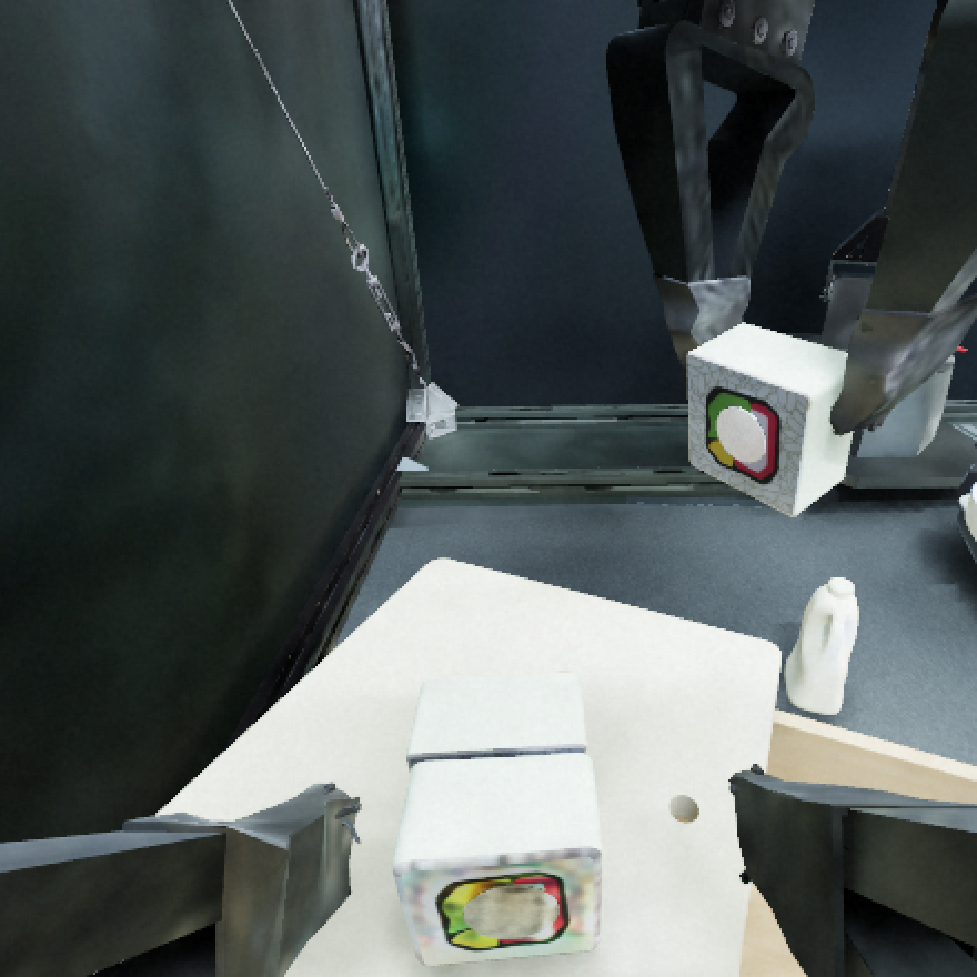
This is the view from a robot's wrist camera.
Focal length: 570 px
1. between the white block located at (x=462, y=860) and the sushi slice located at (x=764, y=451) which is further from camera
sushi slice
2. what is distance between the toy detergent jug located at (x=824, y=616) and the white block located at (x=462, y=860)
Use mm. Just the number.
242
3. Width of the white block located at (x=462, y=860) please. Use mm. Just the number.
36
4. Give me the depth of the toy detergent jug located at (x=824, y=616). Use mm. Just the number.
290
